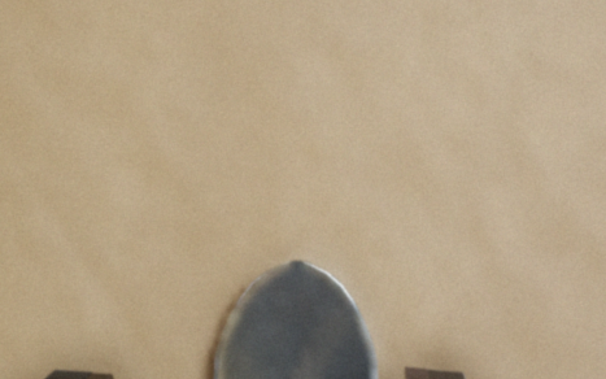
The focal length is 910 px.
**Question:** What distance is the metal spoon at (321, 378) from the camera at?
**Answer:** 113 mm from the camera.

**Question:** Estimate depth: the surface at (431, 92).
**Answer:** I'd estimate 110 mm.

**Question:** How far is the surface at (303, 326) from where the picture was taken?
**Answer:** Depth: 113 mm.

